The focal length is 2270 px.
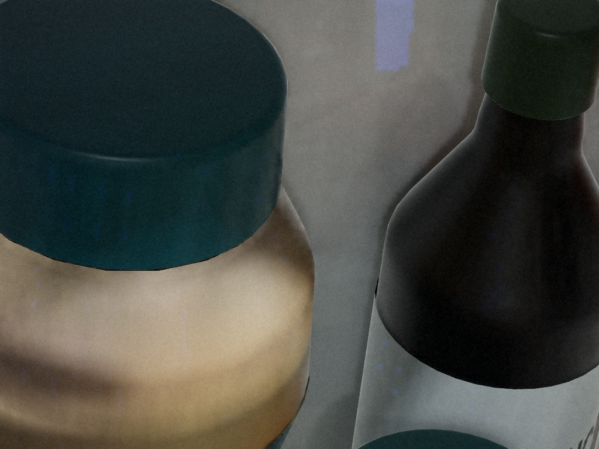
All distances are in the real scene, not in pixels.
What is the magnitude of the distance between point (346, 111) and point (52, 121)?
12.9 centimetres

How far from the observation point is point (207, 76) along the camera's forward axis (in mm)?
467

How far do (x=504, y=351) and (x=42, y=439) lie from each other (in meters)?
0.12

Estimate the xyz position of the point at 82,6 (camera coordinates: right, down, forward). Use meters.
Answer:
(-0.046, -0.046, 0.482)

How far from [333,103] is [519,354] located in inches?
3.02

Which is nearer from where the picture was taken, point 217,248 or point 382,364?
point 217,248

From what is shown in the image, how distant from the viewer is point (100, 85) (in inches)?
18.11

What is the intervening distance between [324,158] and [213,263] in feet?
0.36

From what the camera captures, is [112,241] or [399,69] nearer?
[112,241]

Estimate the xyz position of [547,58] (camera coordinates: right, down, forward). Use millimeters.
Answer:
(56, -38, 513)

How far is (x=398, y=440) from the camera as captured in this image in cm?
54.4

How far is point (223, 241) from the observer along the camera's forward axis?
463 mm

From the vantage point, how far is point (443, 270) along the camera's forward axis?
1.773ft

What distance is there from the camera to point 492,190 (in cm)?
53.5

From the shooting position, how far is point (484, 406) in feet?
1.81

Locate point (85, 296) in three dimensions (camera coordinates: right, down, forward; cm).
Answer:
(-4.3, 1.5, 45.9)

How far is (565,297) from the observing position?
21.22 inches

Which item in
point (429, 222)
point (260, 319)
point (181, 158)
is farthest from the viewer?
point (429, 222)

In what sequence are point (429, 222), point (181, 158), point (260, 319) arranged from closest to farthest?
1. point (181, 158)
2. point (260, 319)
3. point (429, 222)

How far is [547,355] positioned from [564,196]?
3.9 cm

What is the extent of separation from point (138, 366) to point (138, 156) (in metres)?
0.05

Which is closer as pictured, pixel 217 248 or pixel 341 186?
pixel 217 248

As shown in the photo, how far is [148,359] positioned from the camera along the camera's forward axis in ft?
1.52
